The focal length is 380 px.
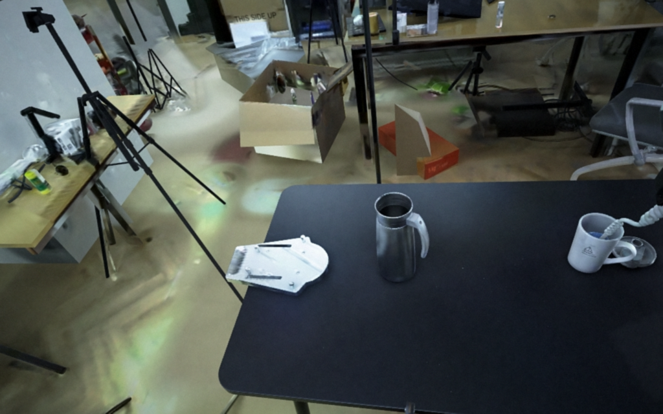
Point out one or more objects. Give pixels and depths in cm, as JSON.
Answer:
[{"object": "white mug", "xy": [580, 254], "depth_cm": 89.6}, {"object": "flat white plate", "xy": [274, 266], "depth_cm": 104.5}, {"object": "tall grey metallic container", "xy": [399, 247], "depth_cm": 88.7}, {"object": "white brush", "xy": [656, 215], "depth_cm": 68.5}]

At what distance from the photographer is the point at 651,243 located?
3.129ft

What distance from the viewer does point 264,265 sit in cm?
105.4

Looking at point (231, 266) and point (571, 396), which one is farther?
point (231, 266)

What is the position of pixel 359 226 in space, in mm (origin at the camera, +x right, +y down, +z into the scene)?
(81, 58, 1138)

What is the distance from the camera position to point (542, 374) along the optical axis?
771mm

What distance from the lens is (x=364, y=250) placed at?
1069 millimetres

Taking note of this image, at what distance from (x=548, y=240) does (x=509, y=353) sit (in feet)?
1.15

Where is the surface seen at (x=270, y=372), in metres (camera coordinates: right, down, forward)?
(-0.134, 0.367, 0.854)

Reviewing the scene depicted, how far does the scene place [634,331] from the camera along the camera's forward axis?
80.6 centimetres

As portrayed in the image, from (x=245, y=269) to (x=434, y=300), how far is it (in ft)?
1.66

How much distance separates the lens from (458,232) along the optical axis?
1.07 meters

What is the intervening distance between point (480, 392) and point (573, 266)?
406 mm

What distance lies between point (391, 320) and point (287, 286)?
27.6cm

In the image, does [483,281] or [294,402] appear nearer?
[483,281]

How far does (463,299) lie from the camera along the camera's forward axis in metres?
0.92

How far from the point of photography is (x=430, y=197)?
1.19 m

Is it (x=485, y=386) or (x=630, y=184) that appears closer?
(x=485, y=386)
